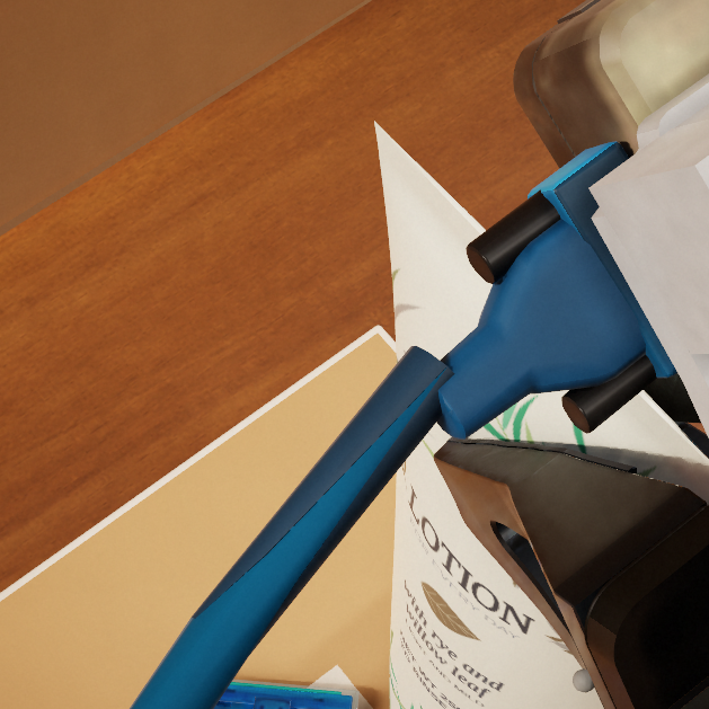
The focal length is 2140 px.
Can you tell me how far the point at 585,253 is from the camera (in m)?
0.206

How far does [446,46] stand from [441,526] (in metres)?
0.445

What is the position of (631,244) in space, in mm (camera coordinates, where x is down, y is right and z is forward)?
(-10, 25, 197)

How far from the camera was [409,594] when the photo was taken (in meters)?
0.370

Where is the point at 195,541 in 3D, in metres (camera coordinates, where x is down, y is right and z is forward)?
(0.050, -0.042, 0.570)

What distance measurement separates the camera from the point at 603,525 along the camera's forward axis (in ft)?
0.822

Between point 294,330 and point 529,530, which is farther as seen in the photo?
point 294,330

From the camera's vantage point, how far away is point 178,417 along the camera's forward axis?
0.699 meters

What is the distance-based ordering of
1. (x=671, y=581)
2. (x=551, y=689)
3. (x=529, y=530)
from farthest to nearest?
(x=551, y=689) → (x=529, y=530) → (x=671, y=581)

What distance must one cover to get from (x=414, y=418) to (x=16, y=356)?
1.707 ft

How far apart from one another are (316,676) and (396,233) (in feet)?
0.848

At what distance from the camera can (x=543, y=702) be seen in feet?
1.179

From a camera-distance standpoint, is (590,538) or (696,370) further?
(590,538)

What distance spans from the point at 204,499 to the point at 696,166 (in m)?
0.409

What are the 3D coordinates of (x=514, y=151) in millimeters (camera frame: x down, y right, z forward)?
(-70, 55, 743)

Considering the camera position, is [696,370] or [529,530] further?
[529,530]

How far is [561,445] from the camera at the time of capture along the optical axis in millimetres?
299

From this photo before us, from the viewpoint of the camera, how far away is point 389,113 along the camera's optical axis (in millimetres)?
750

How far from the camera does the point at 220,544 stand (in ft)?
1.869

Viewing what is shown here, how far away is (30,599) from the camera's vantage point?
1.846 ft

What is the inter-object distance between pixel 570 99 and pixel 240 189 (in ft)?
1.728

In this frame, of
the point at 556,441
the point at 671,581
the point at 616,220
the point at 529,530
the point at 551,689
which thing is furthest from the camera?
the point at 551,689

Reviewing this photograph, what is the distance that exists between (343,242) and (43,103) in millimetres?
113
